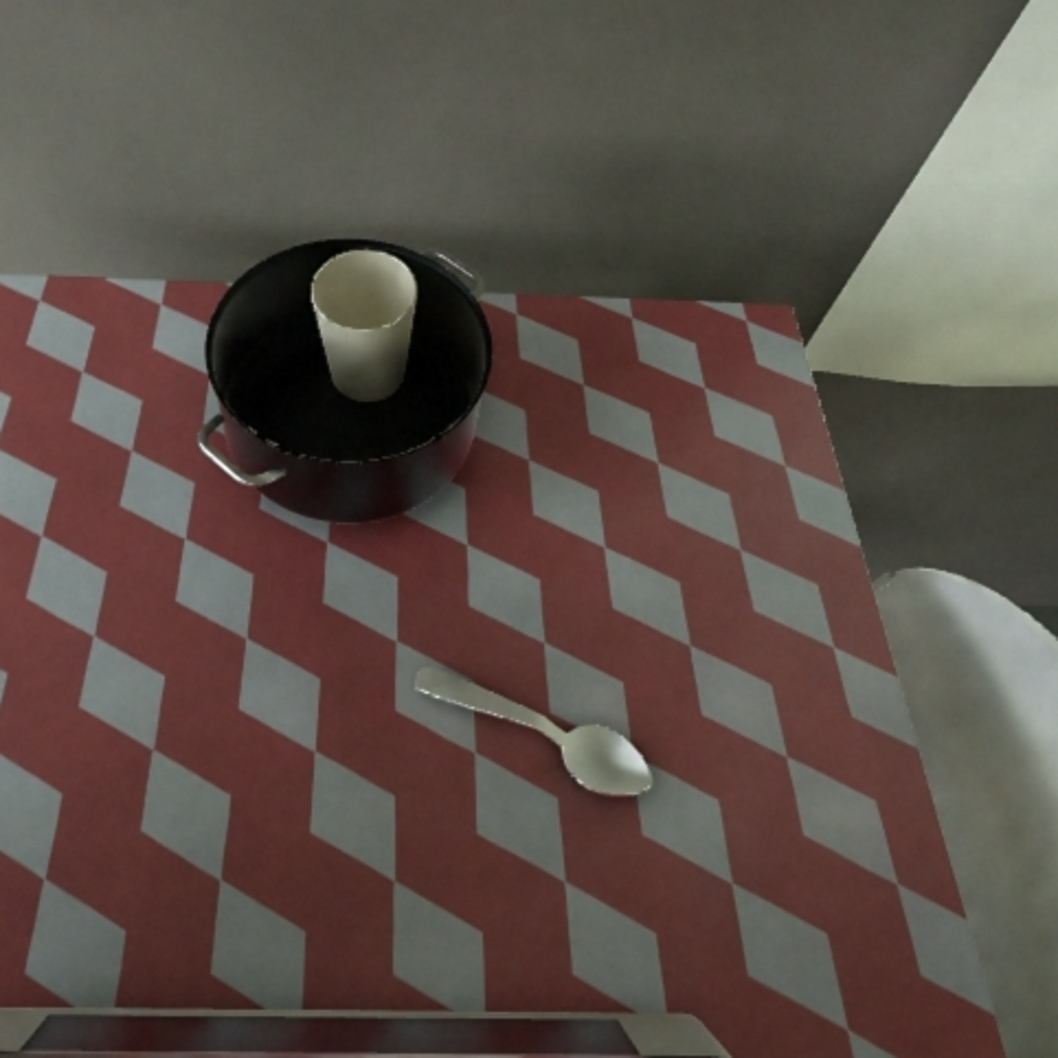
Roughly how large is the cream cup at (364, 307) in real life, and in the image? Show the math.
Physical size ≈ 10.4 cm
Edge pixels: (364, 250), (364, 401)
Size in the image = 401 − 250 = 151 px
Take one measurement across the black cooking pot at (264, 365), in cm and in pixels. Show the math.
Physical size ≈ 19.0 cm
Edge pixels: (325, 522), (364, 239)
Size in the image = √((364 − 325)² + (522 − 239)²) = 286 px
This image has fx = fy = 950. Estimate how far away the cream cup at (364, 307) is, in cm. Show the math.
Distance from the camera = focal length × physical size / size in the image = 950 × 10.4 / 151 = 65.4 cm
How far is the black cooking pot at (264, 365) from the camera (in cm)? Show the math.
Distance from the camera = focal length × physical size / size in the image = 950 × 19.0 / 286 = 63.1 cm
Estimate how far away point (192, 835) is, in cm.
49.9
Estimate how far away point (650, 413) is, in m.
0.67
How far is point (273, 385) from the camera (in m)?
0.66
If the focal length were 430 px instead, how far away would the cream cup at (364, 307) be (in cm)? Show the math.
Distance from the camera = focal length × physical size / size in the image = 430 × 10.4 / 151 = 29.6 cm
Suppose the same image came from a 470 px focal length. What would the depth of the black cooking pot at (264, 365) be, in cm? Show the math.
Distance from the camera = focal length × physical size / size in the image = 470 × 19.0 / 286 = 31.2 cm
